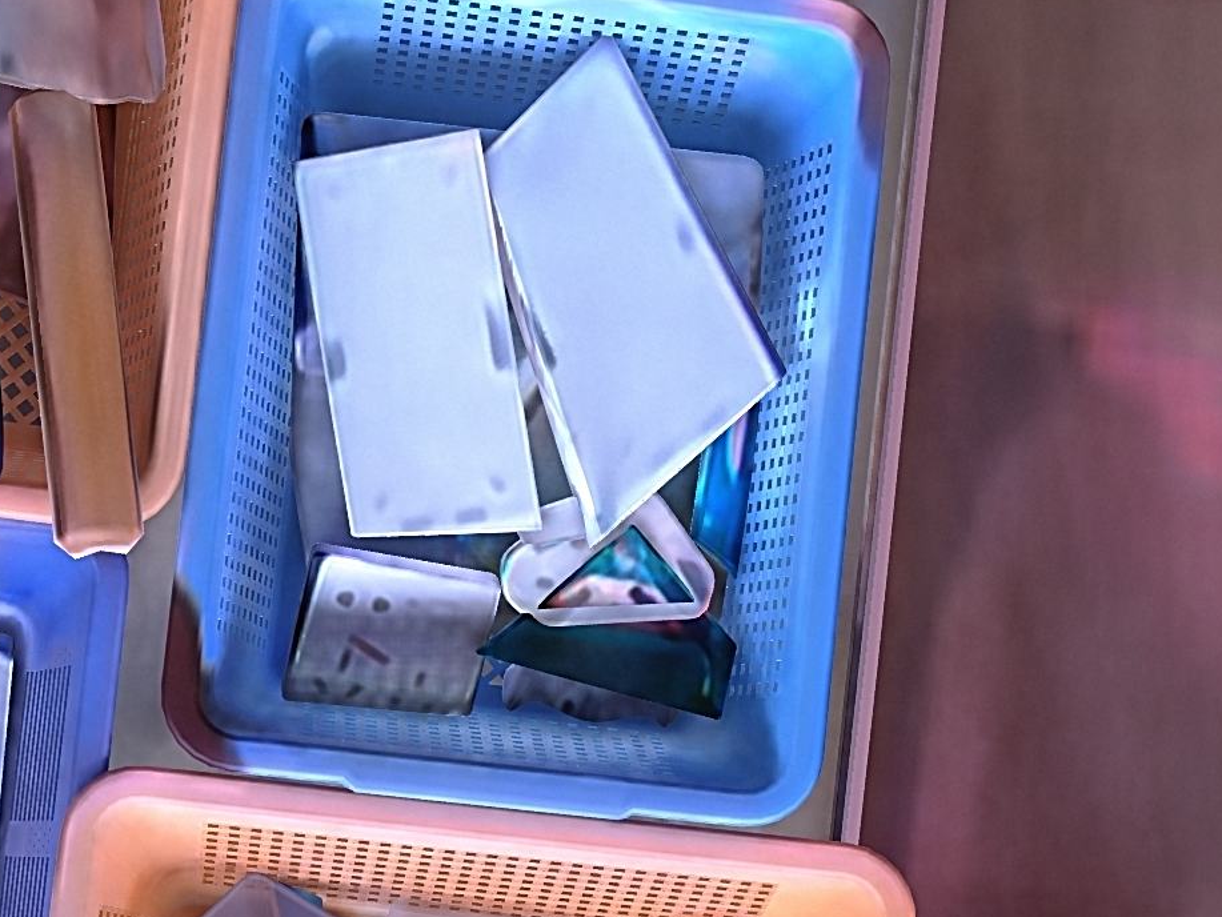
> I need the length of the white box at (x=618, y=372). I need it in m.
0.17
> Please work out how wide the white box at (x=618, y=372) is. I need it in m.
0.10
